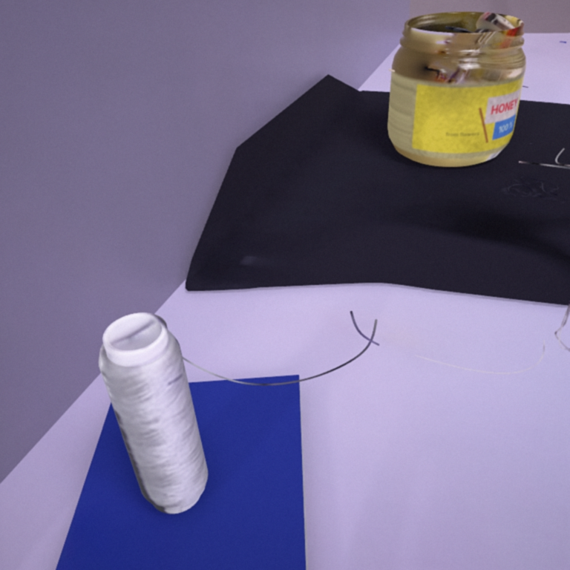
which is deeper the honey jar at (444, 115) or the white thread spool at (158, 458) honey jar
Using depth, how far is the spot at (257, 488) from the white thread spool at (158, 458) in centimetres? 3.4
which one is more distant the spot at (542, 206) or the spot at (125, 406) spot at (542, 206)
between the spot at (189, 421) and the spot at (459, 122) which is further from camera spot at (459, 122)
